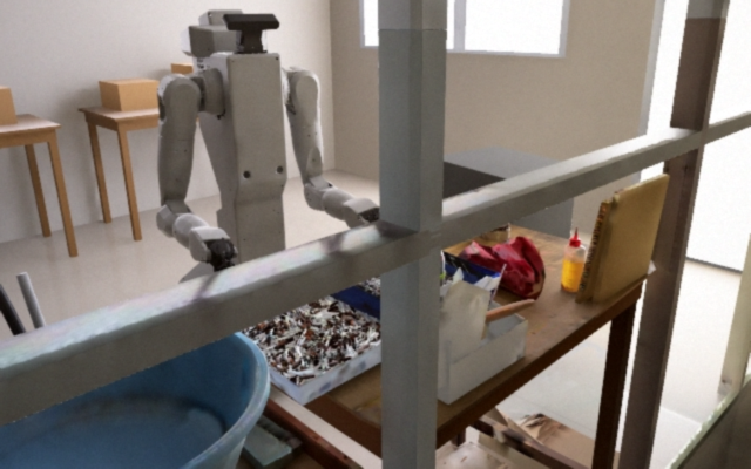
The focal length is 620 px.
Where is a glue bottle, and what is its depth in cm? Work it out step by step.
Location: (572, 249)
Edges: (570, 291), (577, 229)
Size in the image = √((577 − 570)² + (291 − 229)²) = 62 px
Actual size ≈ 13.7 cm
Distance from the camera = focal length × actual size ÷ size in the image = 620 × 13.7 ÷ 62 = 137.0 cm
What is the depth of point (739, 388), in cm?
227.3
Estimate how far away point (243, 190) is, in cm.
209.4
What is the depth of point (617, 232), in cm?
124.0
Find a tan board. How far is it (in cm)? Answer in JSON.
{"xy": [637, 213], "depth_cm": 128.2}
